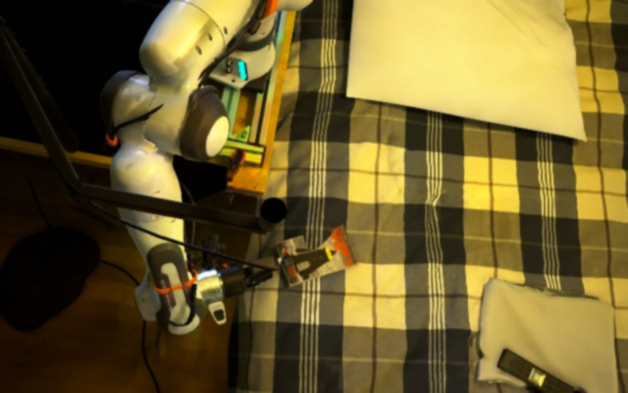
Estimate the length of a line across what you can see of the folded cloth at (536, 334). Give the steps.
Real size ≈ 32.3 cm
Edge pixels: (479, 330), (614, 340)
Size in the image = √((614 - 479)² + (340 - 330)²) = 135 px
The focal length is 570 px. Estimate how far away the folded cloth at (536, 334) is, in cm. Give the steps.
Distance from the camera = focal length · real size / size in the image = 570 · 32.3 / 135 = 136.4 cm
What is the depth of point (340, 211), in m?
1.393
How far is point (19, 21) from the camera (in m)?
1.317
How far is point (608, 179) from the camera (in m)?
1.553
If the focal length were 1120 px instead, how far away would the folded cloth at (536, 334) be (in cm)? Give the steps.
Distance from the camera = focal length · real size / size in the image = 1120 · 32.3 / 135 = 268.0 cm
